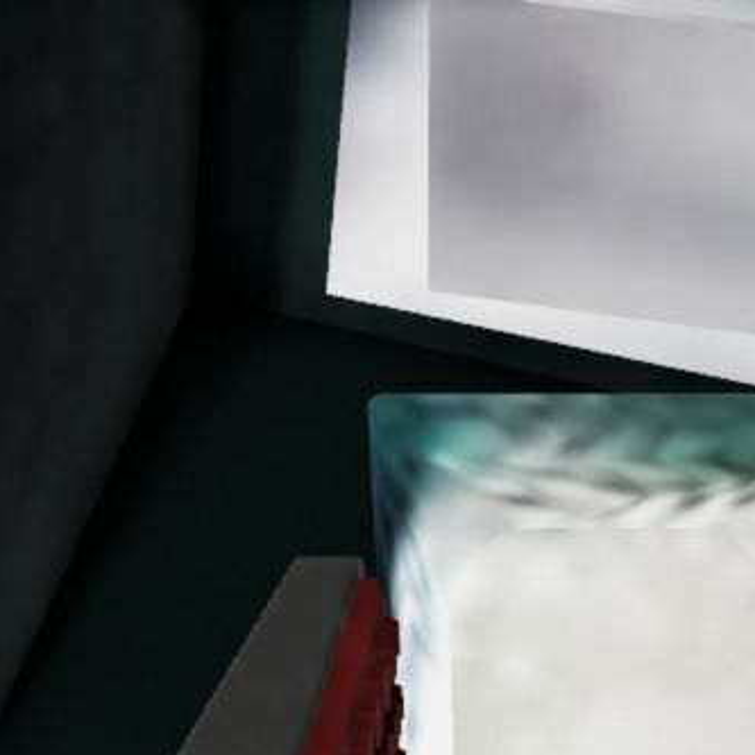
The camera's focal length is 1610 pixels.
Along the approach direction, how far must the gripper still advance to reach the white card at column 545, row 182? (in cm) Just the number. 7.9
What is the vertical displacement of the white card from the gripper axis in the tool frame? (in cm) up by 2.0
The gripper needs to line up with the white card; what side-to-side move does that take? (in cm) left by 0.8
